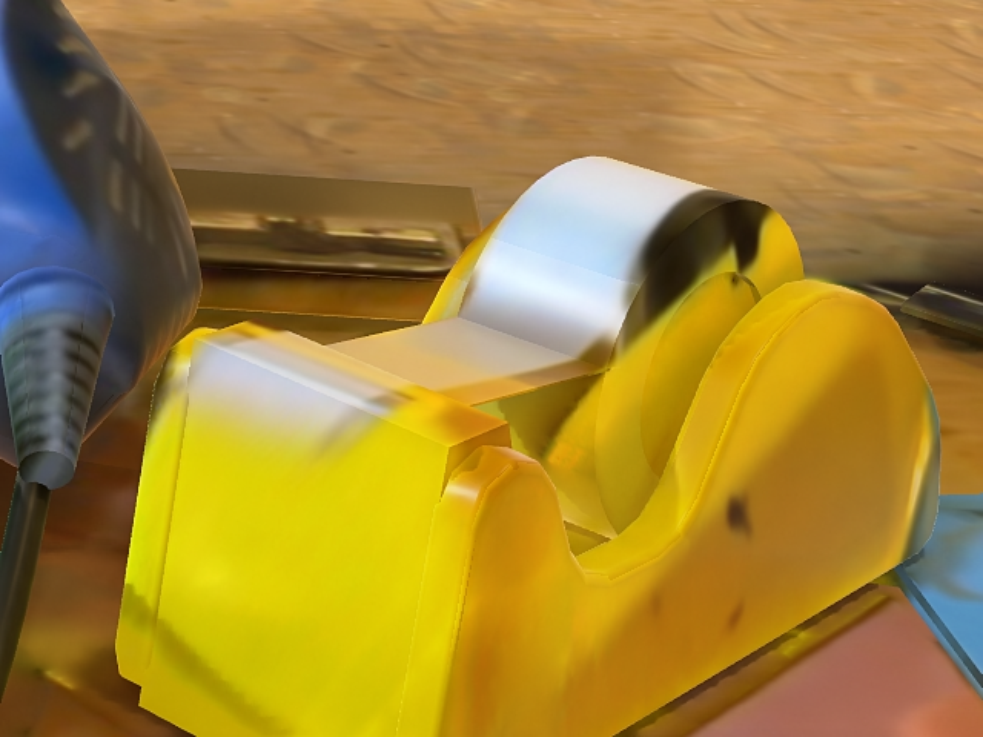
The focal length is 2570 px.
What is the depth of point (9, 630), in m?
0.27
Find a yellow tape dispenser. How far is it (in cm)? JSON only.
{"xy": [774, 429], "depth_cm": 29.5}
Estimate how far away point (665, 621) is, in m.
0.28
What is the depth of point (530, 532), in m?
0.26
